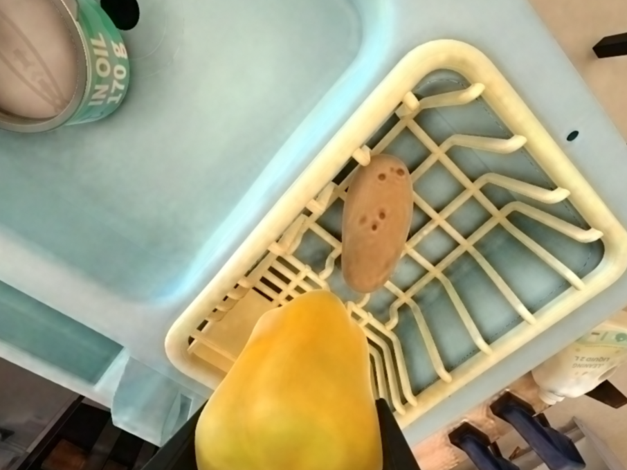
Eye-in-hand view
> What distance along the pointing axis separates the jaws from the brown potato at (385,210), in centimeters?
5.5 centimeters
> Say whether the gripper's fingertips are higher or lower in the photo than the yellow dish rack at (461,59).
Lower
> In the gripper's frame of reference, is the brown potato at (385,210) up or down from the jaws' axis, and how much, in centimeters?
6.0 centimeters up
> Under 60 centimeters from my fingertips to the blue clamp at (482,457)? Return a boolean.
True
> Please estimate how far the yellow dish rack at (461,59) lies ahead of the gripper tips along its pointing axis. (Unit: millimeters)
17 millimeters
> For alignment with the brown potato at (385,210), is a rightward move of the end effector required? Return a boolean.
True
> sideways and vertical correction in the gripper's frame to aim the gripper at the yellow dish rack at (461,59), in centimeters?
5.1 centimeters to the right; 11.0 centimeters up
